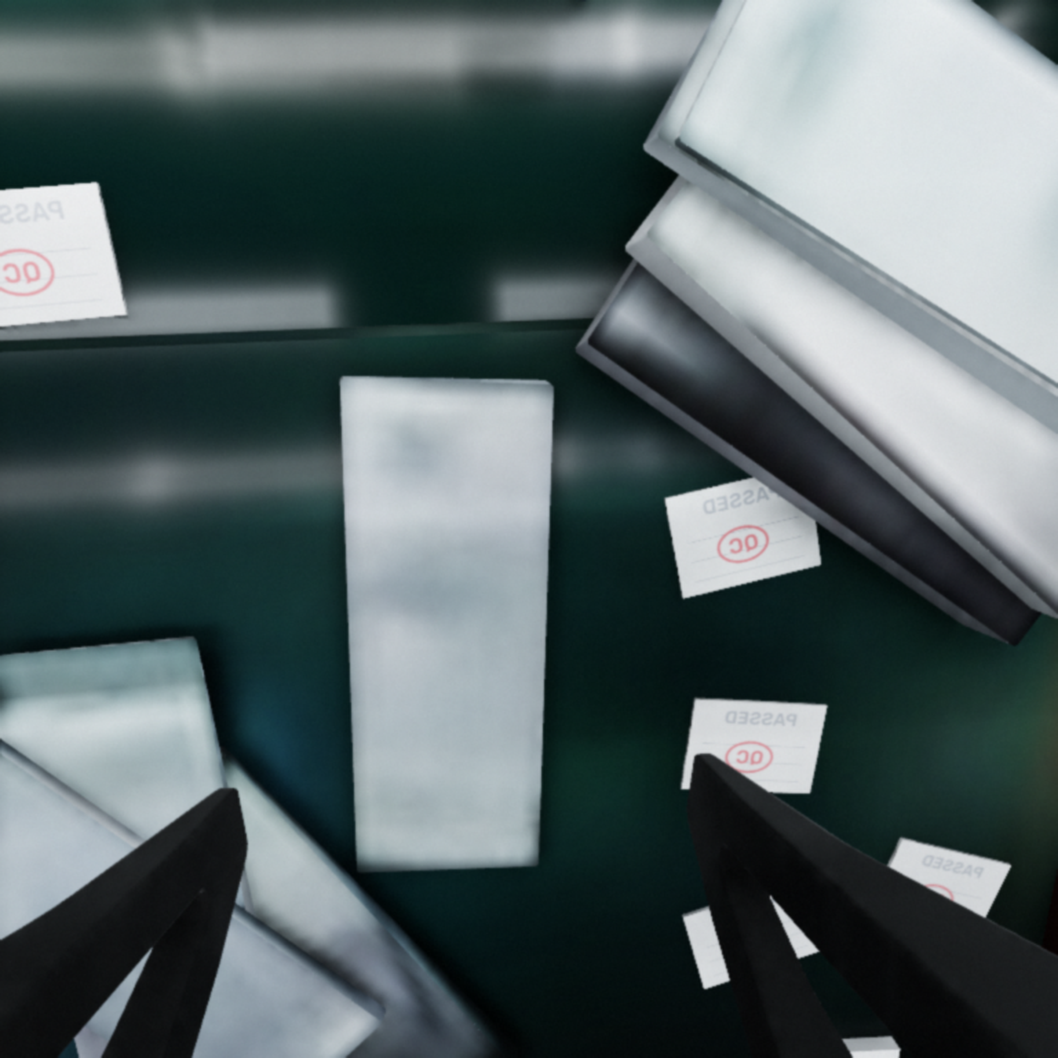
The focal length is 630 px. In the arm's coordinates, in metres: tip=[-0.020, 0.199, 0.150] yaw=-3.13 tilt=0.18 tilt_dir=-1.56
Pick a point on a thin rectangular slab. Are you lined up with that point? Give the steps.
Thin rectangular slab: pixel (436, 469)
Where the gripper would land: (474, 626)
Offset right in the image: about -0.011 m
Offset up in the image: about 0.048 m
Image right, in the arm's axes = (cos(yaw), sin(yaw)) = (cos(-3.13), sin(-3.13)) = (-1.000, -0.012)
Image up, in the arm's axes = (-sin(yaw), cos(yaw)) = (0.012, -1.000)
Move = offset right * image right + offset up * image up = -0.011 * (-1.000, -0.012) + 0.048 * (0.012, -1.000) = (0.012, -0.048) m
New position = tip + move = (-0.020, 0.199) + (0.012, -0.048) = (-0.008, 0.151) m
Distance to move = sqrt(0.012^2 + (-0.048)^2) = 0.049 m
Lined up (within 0.02 m)? 0.049 >= 0.02, so no
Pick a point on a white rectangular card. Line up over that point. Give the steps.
White rectangular card: pixel (712, 544)
Where the gripper would land: (474, 626)
Offset right in the image: about 0.074 m
Offset up in the image: about 0.024 m
Image right, in the arm's axes = (cos(yaw), sin(yaw)) = (cos(-3.13), sin(-3.13)) = (-1.000, -0.012)
Image up, in the arm's axes = (-sin(yaw), cos(yaw)) = (0.012, -1.000)
Move = offset right * image right + offset up * image up = 0.074 * (-1.000, -0.012) + 0.024 * (0.012, -1.000) = (-0.074, -0.025) m
New position = tip + move = (-0.020, 0.199) + (-0.074, -0.025) = (-0.094, 0.174) m
Distance to move = sqrt((-0.074)^2 + (-0.025)^2) = 0.078 m
Lined up already (within 0.02 m)? 0.078 >= 0.02, so no
